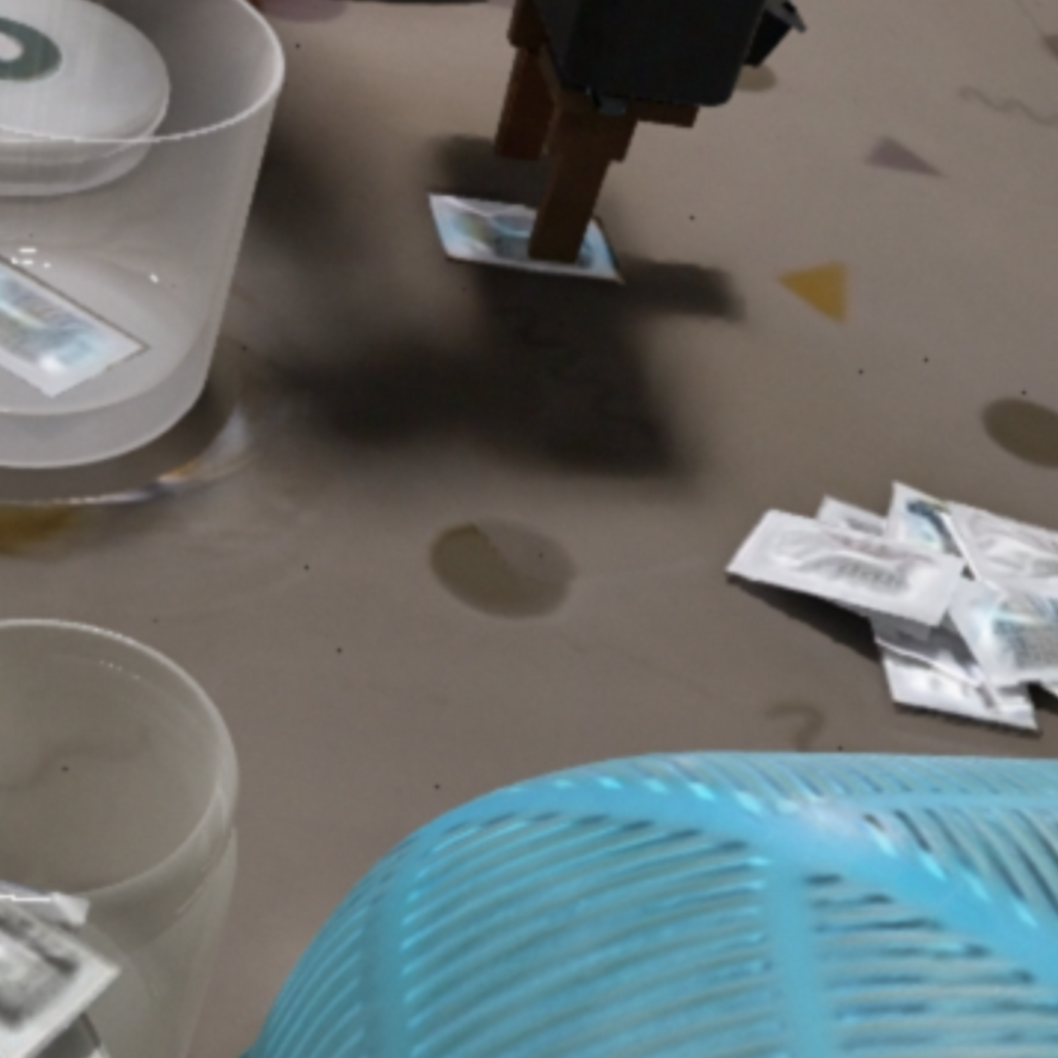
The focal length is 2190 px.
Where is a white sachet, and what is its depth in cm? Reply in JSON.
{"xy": [846, 552], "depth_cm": 53.8}
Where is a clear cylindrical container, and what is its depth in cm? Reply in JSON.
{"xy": [48, 99], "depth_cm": 54.0}
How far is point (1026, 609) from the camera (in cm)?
53.5
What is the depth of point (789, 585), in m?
0.527
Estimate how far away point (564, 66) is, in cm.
53.6
